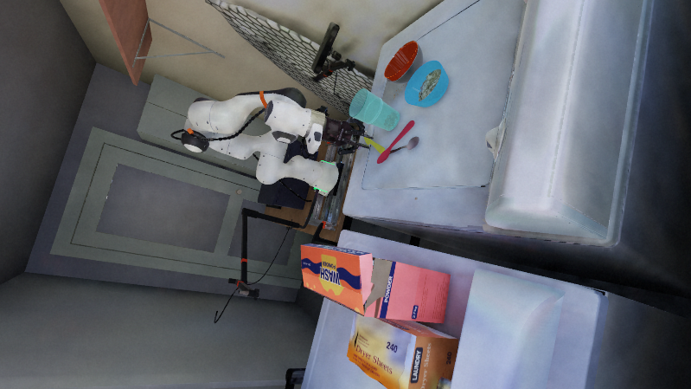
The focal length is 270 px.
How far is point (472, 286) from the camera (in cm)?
40.9
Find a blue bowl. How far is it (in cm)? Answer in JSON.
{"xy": [422, 70], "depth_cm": 74.8}
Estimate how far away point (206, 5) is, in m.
1.180
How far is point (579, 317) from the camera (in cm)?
39.1
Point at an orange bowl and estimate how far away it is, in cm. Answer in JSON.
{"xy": [408, 54], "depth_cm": 83.3}
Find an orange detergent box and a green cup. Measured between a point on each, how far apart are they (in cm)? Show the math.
Orange detergent box: pixel (375, 294), depth ≈ 47.2 cm
Green cup: pixel (373, 110), depth ≈ 78.5 cm
Offset across the image ≈ 43.9 cm
Depth offset = 78.5 − 47.2 = 31.3 cm
Straight-line distance = √(offset across the image² + depth offset²) = √(43.9² + 31.3²) = 53.9 cm
